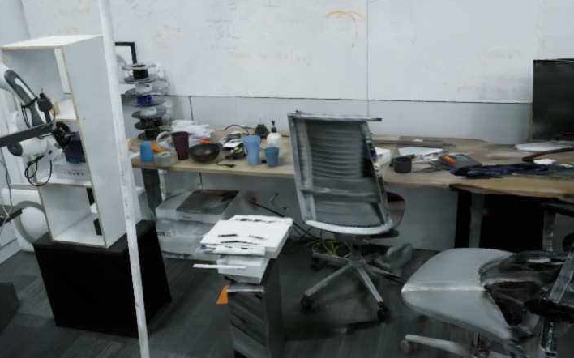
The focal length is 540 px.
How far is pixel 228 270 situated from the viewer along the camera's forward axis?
208.2cm

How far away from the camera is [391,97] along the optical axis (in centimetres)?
286.9

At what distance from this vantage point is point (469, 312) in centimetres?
186.4

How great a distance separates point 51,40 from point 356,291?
1.891m

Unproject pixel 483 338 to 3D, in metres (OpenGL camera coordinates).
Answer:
(0.755, -0.615, -2.051)

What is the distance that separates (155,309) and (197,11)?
1645 millimetres

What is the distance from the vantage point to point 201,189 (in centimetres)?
342.0

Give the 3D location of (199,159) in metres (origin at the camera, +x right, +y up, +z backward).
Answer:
(-0.437, 0.095, -2.684)

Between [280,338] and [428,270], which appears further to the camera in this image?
[280,338]

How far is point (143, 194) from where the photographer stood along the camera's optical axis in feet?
10.920

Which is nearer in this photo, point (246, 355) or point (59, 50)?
point (246, 355)

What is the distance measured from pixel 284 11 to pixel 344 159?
102.8 centimetres

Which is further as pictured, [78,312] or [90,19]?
[90,19]

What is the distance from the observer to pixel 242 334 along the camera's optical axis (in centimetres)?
213.9

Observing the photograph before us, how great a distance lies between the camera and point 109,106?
238.3 centimetres

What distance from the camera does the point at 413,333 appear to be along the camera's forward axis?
2497 millimetres

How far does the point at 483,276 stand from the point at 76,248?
1.766 m
